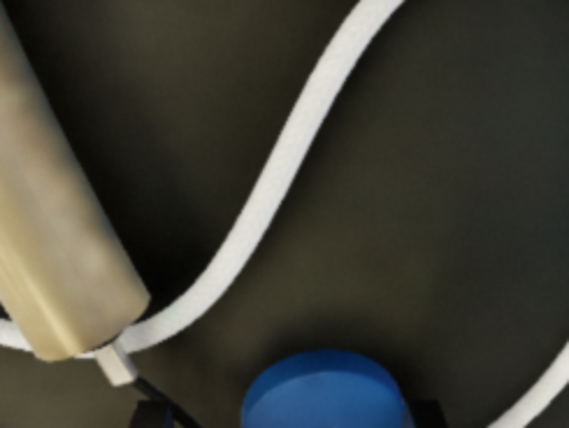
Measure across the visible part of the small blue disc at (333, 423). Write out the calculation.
True size: about 3.3 cm
Opposite edges: (242, 423), (401, 423)
Size in pixels = 401 - 242 = 159 px
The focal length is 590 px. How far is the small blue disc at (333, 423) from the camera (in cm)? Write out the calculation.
Depth = focal length * true size / size in pixels = 590 * 3.3 / 159 = 12.2 cm
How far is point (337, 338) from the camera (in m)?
0.122
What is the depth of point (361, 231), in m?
0.113
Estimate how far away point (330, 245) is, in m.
0.114
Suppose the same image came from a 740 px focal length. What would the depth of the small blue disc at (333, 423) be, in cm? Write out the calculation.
Depth = focal length * true size / size in pixels = 740 * 3.3 / 159 = 15.4 cm
